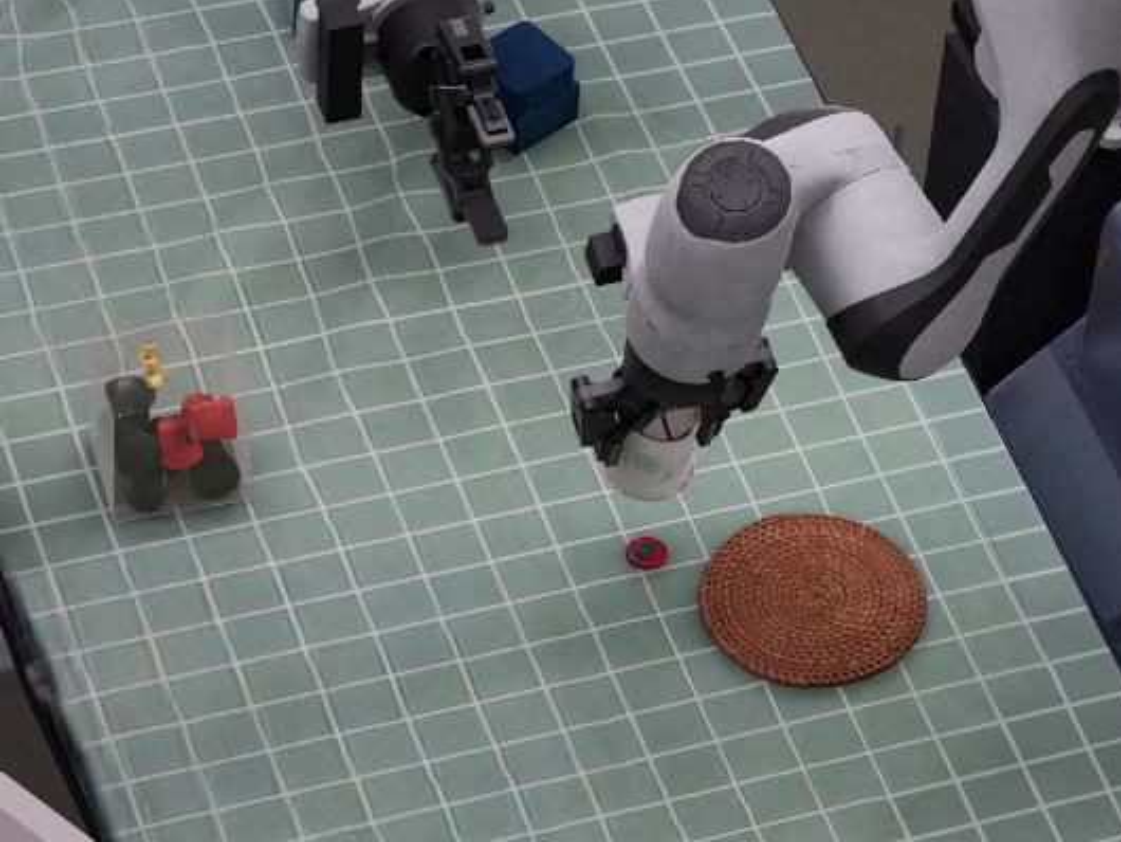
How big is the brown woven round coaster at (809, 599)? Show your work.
Actual size ≈ 15.5 cm
Endpoints: (697, 600), (925, 600)
Size in pixels = 925 − 697 = 228 px
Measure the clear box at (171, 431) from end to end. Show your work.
Actual size ≈ 13.4 cm
Endpoints: (154, 317), (183, 509)
Size in pixels = √((183 − 154)² + (509 − 317)²) = 194 px
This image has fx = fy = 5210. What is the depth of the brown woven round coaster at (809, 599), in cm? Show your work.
Distance = focal length × actual size / size in pixels = 5210 × 15.5 / 228 = 354.2 cm
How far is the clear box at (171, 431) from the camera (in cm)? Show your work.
Distance = focal length × actual size / size in pixels = 5210 × 13.4 / 194 = 359.9 cm
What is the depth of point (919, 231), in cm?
322.3
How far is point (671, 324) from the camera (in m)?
3.262
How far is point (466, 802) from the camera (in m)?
3.404
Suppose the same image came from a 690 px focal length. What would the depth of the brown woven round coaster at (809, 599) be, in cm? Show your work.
Distance = focal length × actual size / size in pixels = 690 × 15.5 / 228 = 46.9 cm
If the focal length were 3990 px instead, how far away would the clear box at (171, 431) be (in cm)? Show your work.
Distance = focal length × actual size / size in pixels = 3990 × 13.4 / 194 = 275.6 cm
